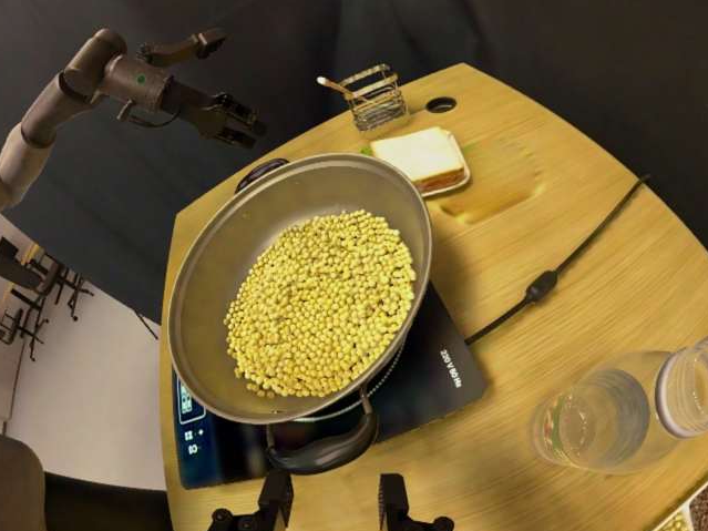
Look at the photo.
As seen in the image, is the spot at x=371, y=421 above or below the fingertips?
above
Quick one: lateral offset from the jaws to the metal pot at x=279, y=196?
86 millimeters to the left
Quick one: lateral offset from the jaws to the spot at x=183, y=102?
207 millimeters to the left
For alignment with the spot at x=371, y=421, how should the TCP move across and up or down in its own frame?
17 millimeters to the right, 23 millimeters down
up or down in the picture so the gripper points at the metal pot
up
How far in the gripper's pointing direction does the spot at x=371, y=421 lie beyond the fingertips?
68 millimeters
